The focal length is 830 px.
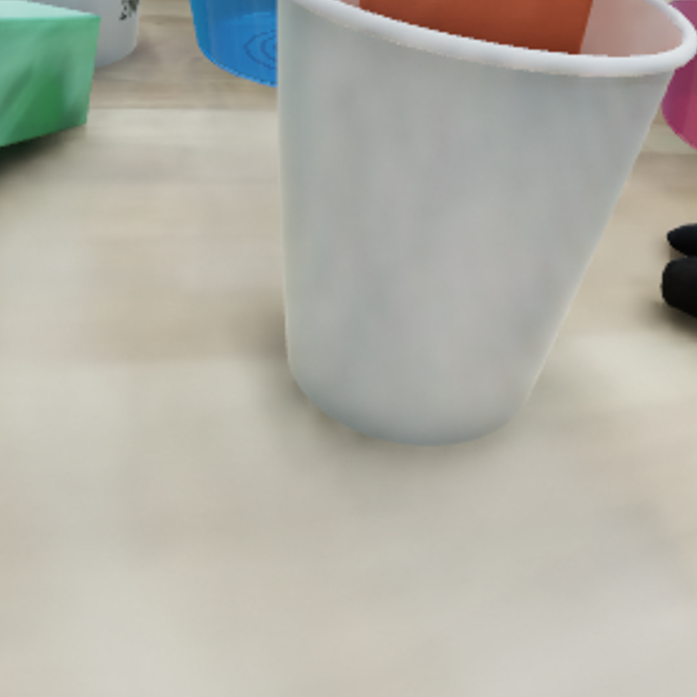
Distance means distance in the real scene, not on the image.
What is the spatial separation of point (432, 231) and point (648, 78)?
42 mm

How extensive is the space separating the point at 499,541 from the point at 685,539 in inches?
1.52

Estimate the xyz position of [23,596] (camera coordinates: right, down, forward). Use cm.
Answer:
(-5.7, 4.4, 13.2)

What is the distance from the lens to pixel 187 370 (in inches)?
7.11

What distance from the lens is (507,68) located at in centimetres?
10.9

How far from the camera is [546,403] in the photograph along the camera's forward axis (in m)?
0.18

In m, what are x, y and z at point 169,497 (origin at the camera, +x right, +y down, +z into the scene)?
(-0.034, 0.028, 0.154)

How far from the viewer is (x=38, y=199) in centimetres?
22.5

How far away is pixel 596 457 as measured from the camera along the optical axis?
0.562 feet

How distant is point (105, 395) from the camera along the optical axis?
17.2 cm

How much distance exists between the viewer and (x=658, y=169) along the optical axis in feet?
0.94

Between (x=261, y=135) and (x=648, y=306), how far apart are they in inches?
5.46

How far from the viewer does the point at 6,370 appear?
173mm

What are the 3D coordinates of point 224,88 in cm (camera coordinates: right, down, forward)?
(-4.9, -9.6, 29.8)

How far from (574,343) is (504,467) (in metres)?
0.05

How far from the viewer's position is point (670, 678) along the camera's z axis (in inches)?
5.10

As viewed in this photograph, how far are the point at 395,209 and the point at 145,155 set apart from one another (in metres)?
0.15
